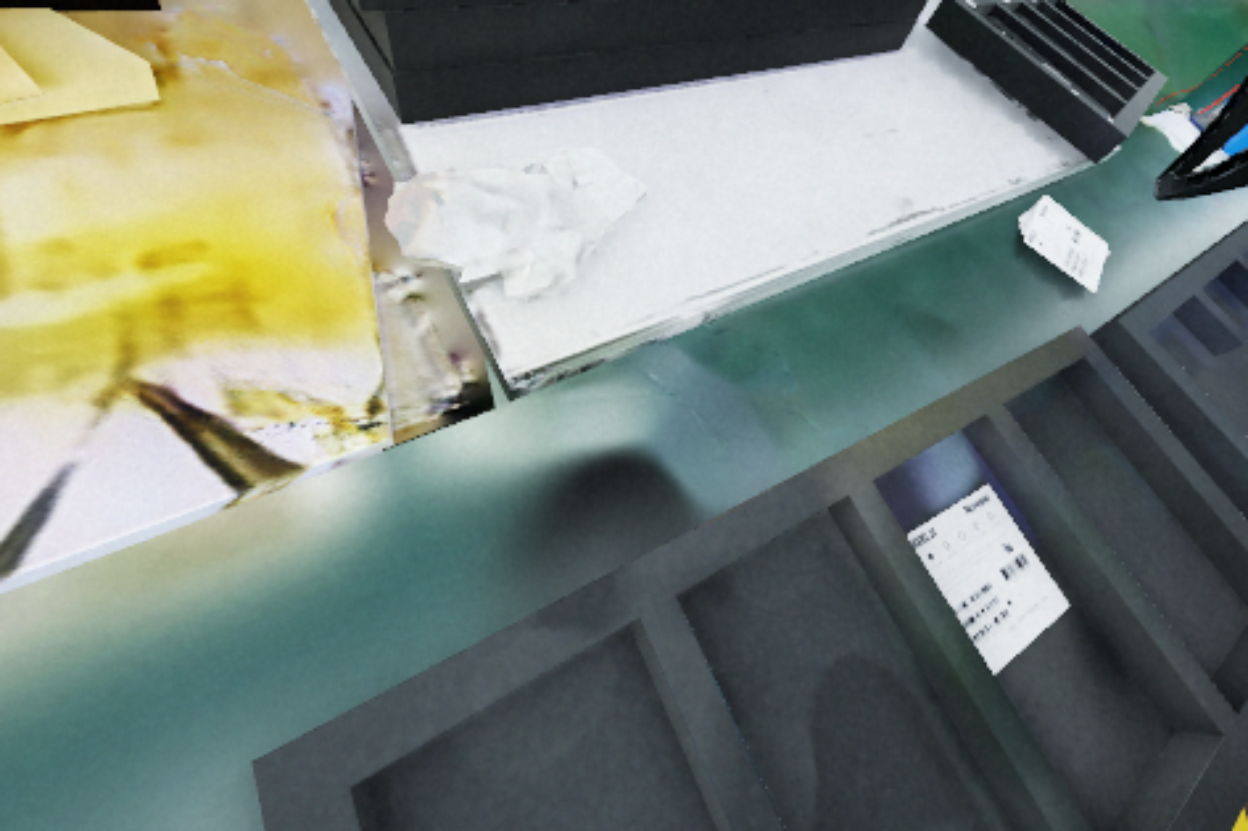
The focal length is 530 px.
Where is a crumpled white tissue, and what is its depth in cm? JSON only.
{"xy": [560, 225], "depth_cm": 28.2}
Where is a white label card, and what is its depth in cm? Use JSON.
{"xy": [1072, 249], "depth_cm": 46.4}
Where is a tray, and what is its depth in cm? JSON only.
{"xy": [1061, 106], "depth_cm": 50.4}
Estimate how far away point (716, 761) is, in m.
0.19
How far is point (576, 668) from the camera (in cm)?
21.0
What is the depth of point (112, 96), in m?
0.27
